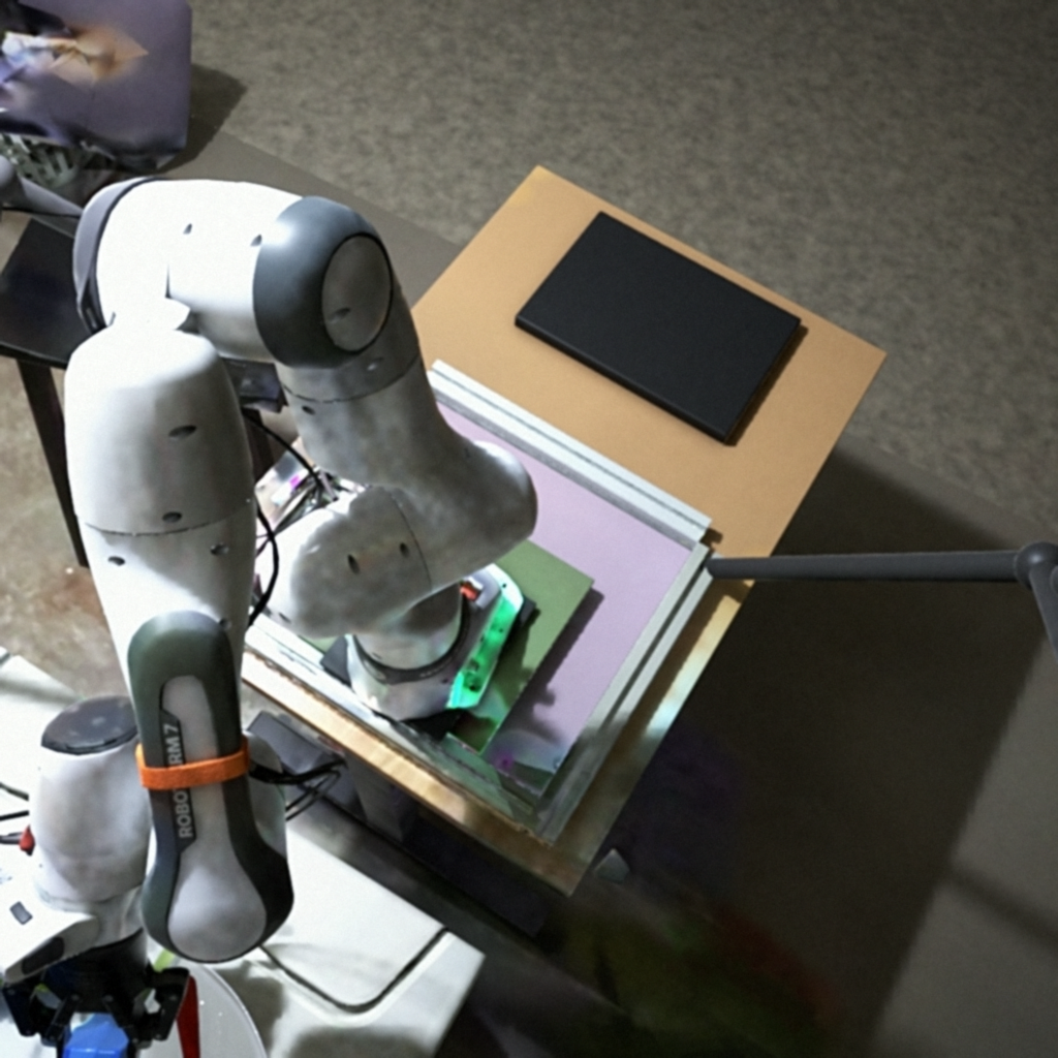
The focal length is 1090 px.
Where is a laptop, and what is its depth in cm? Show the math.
Position in the image: (643, 337)
Endpoints: (556, 264), (763, 382)
Apparent size = √((763 − 556)² + (382 − 264)²) = 238 px
Real size ≈ 34.0 cm
Depth = focal length × real size ÷ apparent size = 1090 × 34.0 ÷ 238 = 155.7 cm
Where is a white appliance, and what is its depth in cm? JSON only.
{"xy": [329, 953], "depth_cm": 107.4}
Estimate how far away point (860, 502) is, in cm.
235.0
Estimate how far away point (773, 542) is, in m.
1.423
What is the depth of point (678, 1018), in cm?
187.4
